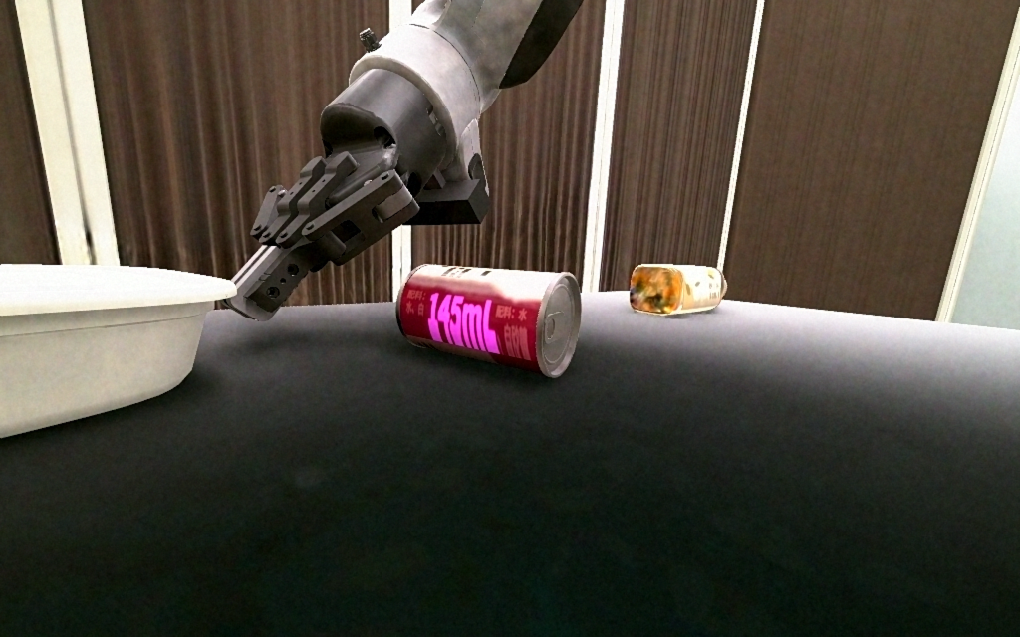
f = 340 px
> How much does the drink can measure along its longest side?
10.0 centimetres
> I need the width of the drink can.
4.7 centimetres
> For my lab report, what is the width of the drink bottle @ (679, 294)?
5.6 centimetres
